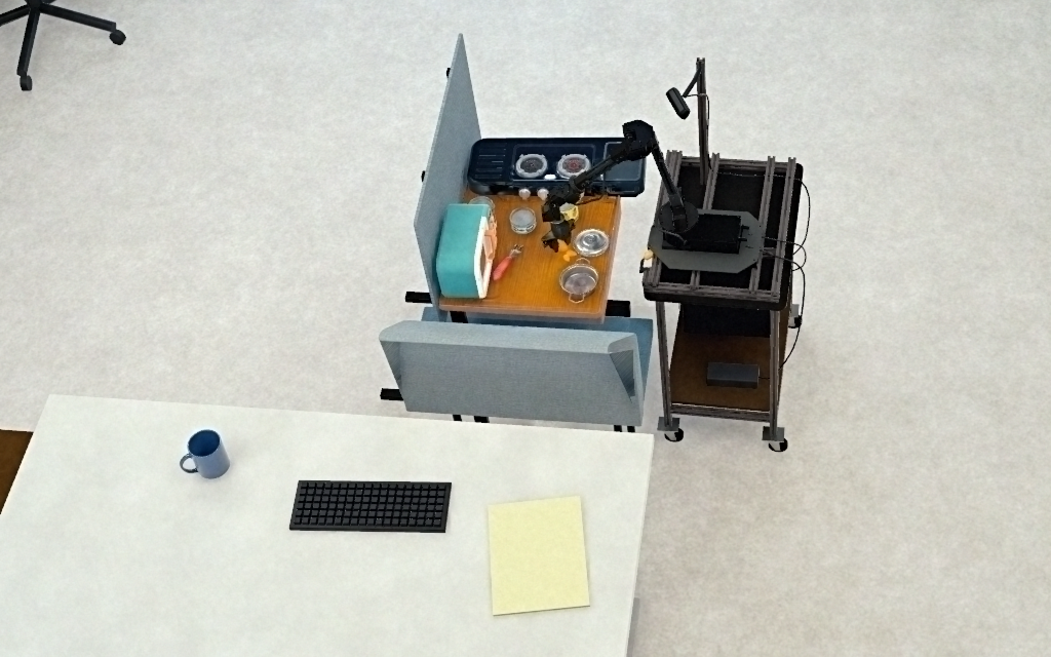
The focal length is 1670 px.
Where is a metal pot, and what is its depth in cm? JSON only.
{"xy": [581, 283], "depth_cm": 419.8}
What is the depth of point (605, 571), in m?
3.644
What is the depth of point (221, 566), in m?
3.759
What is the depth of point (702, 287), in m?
4.167
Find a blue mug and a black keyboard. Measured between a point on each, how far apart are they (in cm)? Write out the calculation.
Blue mug: at (201, 441), depth ≈ 390.9 cm
Black keyboard: at (318, 499), depth ≈ 381.9 cm
Gap across the image ≈ 31.1 cm
Depth gap = 390.9 - 381.9 = 9.0 cm
Distance = √(gap across the image² + depth gap²) = √(31.1² + 9.0²) = 32.4 cm
